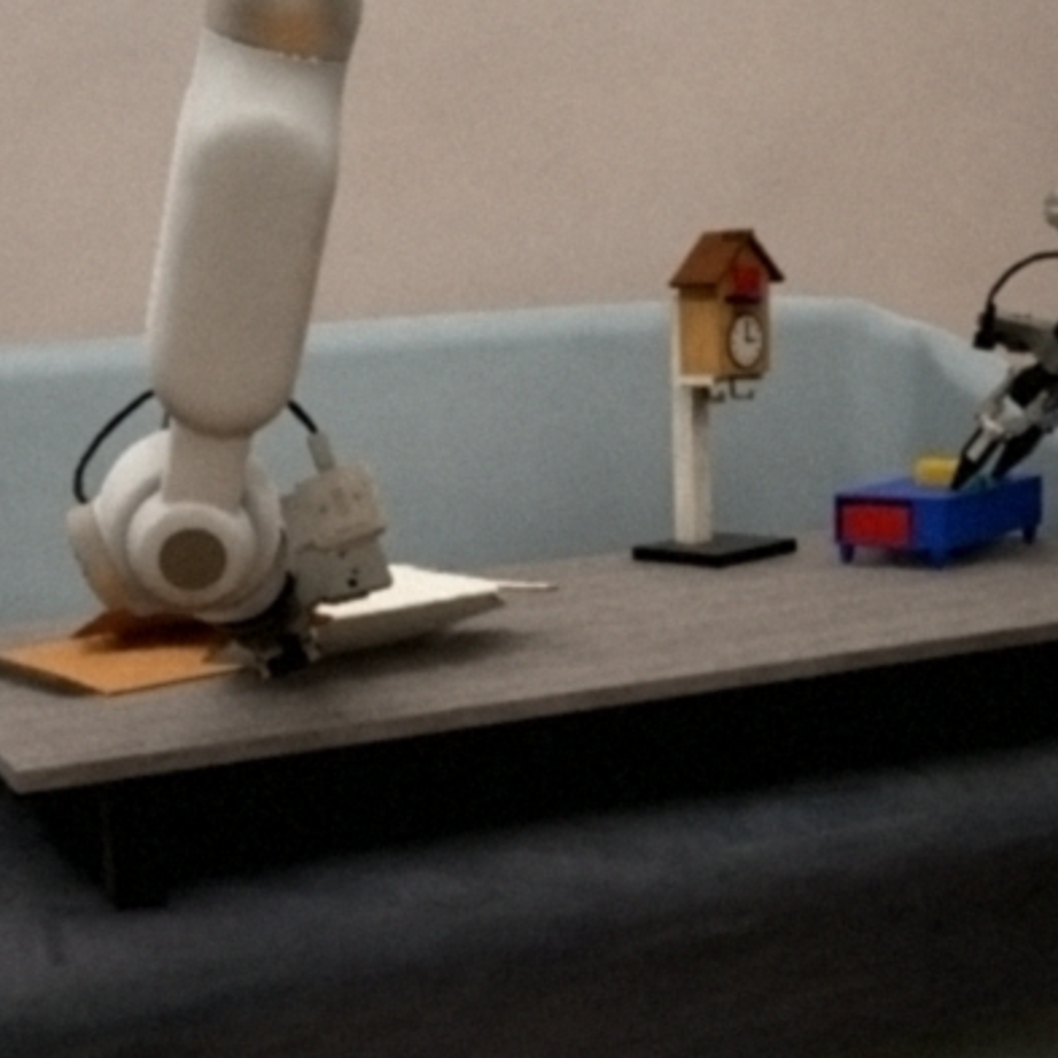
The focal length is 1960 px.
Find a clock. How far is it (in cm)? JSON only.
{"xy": [717, 324], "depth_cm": 166.6}
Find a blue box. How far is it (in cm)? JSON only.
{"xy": [935, 512], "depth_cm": 161.8}
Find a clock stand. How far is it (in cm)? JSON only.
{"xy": [687, 529], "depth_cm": 176.3}
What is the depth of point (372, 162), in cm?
201.1
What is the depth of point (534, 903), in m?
1.230
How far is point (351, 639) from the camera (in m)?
1.368
